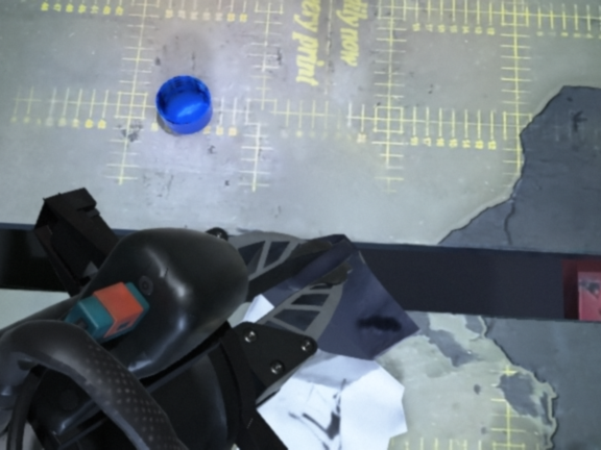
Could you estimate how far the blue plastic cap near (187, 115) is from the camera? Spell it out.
fifty-eight centimetres

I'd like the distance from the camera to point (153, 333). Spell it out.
nineteen centimetres

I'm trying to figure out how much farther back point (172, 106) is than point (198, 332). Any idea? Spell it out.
thirty-nine centimetres

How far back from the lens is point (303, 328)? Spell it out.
thirty-one centimetres

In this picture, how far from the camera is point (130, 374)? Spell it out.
sixteen centimetres

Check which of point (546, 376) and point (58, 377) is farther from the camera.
point (546, 376)

